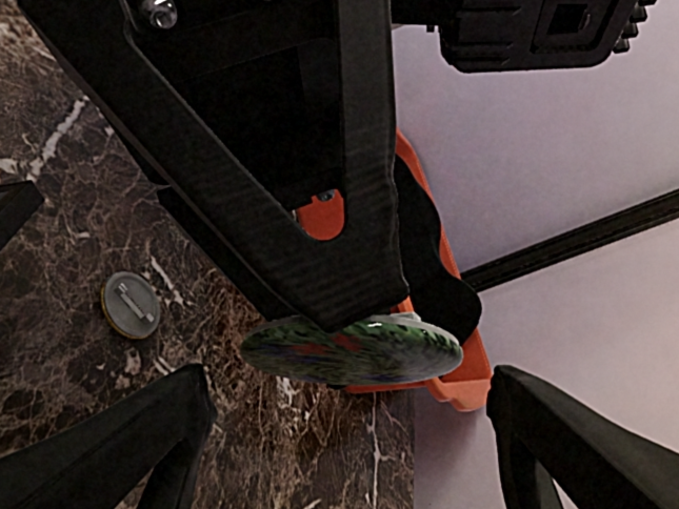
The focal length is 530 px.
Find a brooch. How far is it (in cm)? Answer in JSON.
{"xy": [381, 363], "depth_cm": 9.8}
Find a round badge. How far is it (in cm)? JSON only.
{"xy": [141, 319], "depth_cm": 33.0}
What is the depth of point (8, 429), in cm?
24.2
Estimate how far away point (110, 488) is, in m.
0.07
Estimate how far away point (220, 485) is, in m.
0.34
